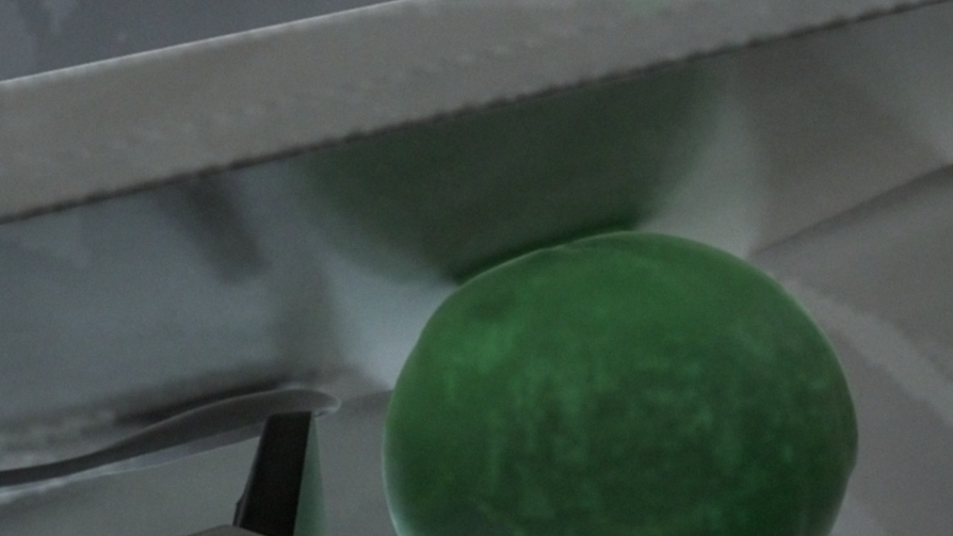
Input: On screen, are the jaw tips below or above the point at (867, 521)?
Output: In the picture, the jaw tips are above the point at (867, 521).
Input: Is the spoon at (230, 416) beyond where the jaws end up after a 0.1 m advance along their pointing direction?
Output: no
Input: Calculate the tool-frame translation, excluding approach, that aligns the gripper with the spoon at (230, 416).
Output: Shift it 0.063 m to the left and 0.018 m down.
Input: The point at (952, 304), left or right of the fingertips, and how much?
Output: Just about 0.073 m to the right.
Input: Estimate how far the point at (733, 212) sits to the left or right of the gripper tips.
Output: It's 0.020 m to the right.
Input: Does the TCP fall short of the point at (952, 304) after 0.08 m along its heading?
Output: no
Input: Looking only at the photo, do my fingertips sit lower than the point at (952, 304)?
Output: Yes.
